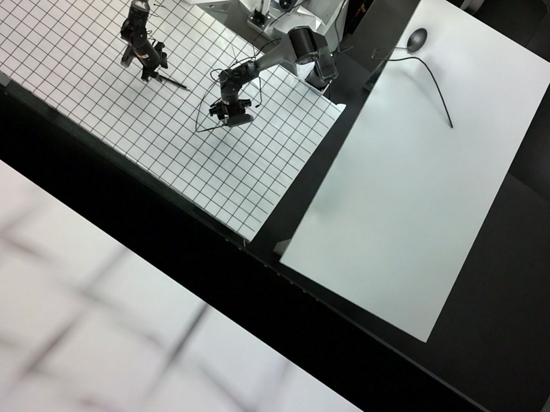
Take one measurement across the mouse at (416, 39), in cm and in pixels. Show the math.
Actual size ≈ 10.6 cm
Opposite edges: (409, 51), (424, 28)
Size in the image = √((424 − 409)² + (51 − 28)²) = 27 px
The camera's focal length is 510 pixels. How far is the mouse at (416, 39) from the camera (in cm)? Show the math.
Distance = focal length × actual size / size in the image = 510 × 10.6 / 27 = 200.2 cm
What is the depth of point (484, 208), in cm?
192.6
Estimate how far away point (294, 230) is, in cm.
258.4
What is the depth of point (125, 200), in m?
2.499
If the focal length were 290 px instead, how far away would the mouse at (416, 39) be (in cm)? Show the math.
Distance = focal length × actual size / size in the image = 290 × 10.6 / 27 = 113.9 cm
